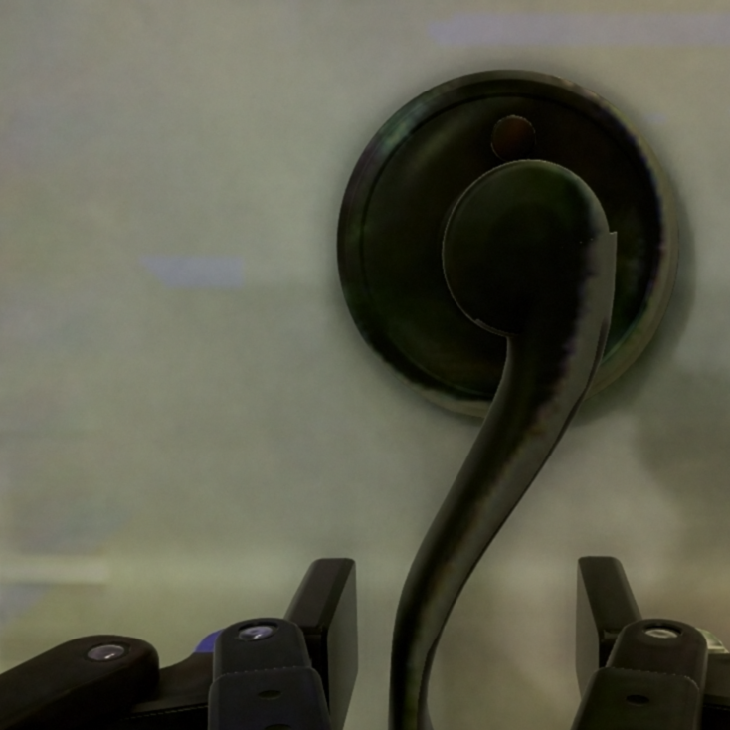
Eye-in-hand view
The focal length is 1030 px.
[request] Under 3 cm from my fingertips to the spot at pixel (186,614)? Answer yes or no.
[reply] No
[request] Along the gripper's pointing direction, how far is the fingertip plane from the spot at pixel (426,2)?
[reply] 2.5 cm
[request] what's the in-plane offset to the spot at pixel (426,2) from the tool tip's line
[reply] 0.8 cm left and 11.1 cm up
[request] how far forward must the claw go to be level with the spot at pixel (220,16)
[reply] 2.5 cm
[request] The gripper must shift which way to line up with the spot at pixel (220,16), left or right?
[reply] Left
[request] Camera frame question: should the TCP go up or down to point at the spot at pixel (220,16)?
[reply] Up
